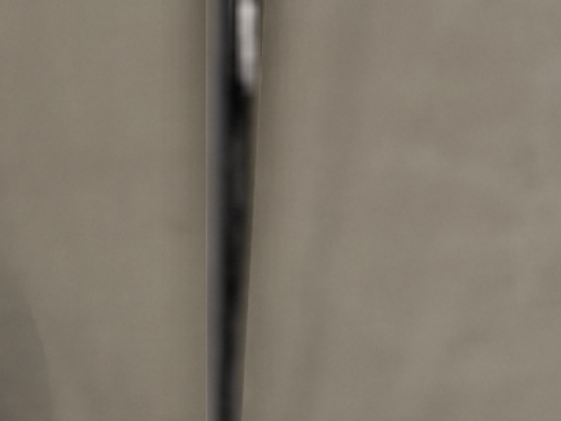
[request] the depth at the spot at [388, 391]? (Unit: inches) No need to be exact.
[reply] 3 in
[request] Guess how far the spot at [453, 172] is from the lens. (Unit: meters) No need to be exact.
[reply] 0.06 m
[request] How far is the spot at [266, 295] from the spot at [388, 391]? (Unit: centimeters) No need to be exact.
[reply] 2 cm
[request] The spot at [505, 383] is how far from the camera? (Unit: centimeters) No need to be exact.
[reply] 8 cm
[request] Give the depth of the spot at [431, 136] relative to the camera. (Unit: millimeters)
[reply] 62 mm
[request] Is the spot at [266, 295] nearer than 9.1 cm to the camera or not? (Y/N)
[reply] Y
